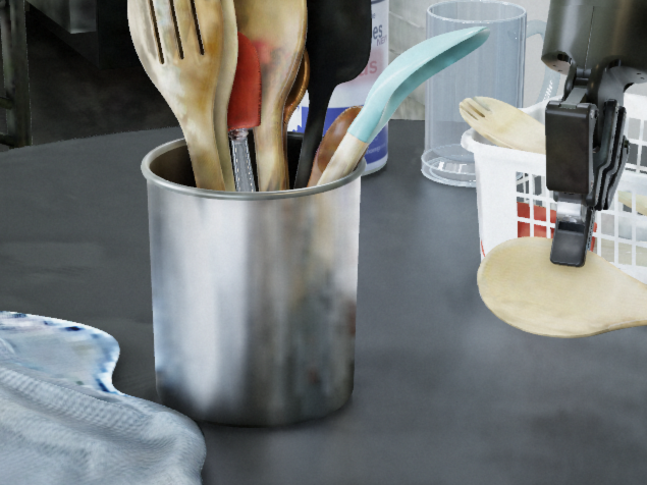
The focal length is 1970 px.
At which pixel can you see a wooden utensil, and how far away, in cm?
(187, 101), 129.5 cm

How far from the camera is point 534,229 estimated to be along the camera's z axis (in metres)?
1.49

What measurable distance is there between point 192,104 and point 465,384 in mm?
261

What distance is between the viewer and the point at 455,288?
4.887ft

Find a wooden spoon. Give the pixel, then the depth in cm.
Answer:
(520, 267), 124.4 cm

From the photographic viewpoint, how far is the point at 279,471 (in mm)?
1197

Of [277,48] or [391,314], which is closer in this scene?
[277,48]

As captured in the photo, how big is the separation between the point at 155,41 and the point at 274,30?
0.08 m

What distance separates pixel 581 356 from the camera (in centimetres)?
136.6

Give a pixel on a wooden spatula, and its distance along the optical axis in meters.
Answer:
(217,118), 1.299 meters

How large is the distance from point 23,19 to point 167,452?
1.29 meters

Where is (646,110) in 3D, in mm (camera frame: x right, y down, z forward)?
(256, -105, 1561)

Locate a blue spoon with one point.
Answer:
(429,60)

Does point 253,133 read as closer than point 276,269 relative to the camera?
No

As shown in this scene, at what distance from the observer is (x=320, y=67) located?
4.314 feet

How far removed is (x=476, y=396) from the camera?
1301 mm

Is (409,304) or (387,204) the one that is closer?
(409,304)

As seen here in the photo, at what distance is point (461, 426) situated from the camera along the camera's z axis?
1258 millimetres

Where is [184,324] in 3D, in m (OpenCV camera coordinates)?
(-0.087, 0.052, 1.242)

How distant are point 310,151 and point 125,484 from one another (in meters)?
0.28

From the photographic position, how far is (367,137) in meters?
1.23
